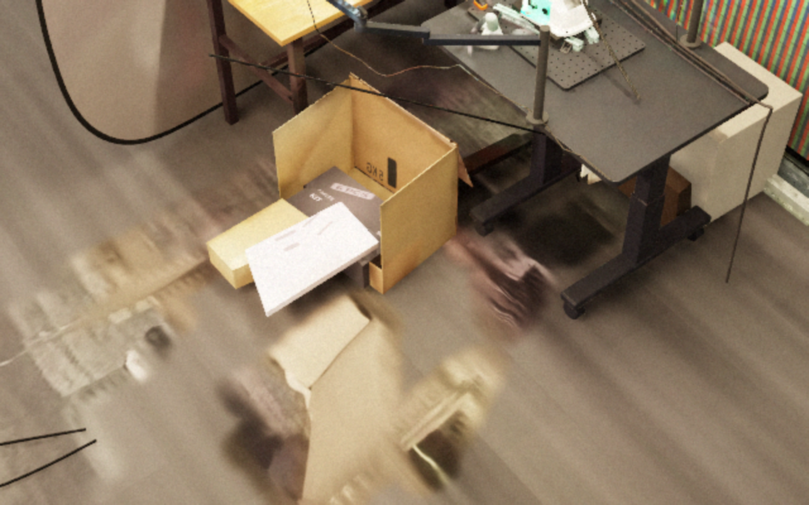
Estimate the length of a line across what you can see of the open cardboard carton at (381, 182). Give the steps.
True size: about 60.7 cm
Edges: (305, 109), (444, 243)
Size in pixels = sqrt((444 - 305)^2 + (243 - 109)^2) = 193 px
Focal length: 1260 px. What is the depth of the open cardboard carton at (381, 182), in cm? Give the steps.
Depth = focal length * true size / size in pixels = 1260 * 60.7 / 193 = 396.3 cm
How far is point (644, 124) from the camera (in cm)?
336.6
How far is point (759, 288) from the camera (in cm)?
388.5
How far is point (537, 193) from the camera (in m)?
4.05
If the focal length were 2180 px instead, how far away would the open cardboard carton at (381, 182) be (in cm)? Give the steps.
Depth = focal length * true size / size in pixels = 2180 * 60.7 / 193 = 685.6 cm
